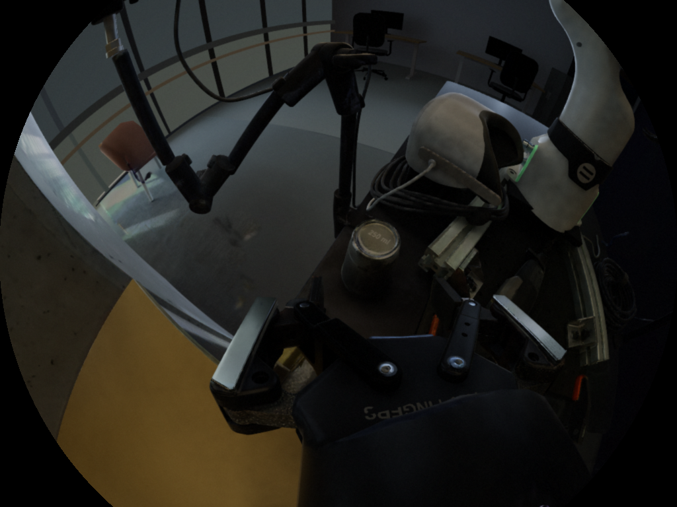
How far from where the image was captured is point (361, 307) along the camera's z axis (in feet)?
0.855

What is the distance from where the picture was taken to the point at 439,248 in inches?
9.45

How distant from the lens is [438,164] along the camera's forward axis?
0.238 metres

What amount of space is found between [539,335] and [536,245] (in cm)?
33.2

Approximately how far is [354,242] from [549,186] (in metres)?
0.308

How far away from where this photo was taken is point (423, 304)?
0.262m

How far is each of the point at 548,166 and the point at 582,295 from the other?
0.214 metres

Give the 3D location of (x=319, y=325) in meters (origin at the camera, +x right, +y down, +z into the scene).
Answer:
(-0.008, 0.029, 0.092)

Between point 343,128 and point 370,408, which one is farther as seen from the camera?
point 343,128

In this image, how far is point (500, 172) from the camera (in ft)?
1.073

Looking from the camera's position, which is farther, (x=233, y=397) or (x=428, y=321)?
(x=428, y=321)

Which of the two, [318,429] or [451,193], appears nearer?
[318,429]

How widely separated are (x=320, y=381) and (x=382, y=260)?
15.2 centimetres

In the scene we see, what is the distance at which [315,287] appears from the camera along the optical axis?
135 mm

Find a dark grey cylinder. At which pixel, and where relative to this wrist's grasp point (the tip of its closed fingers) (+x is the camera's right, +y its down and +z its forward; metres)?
(517, 286), offset (0.183, 0.017, 0.050)

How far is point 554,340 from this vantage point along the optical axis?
0.217 ft

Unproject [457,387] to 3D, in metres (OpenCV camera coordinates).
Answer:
(0.040, 0.045, 0.063)

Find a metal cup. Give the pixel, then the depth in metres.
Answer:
[372,252], 0.216 metres

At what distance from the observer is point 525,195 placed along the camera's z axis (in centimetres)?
27.9
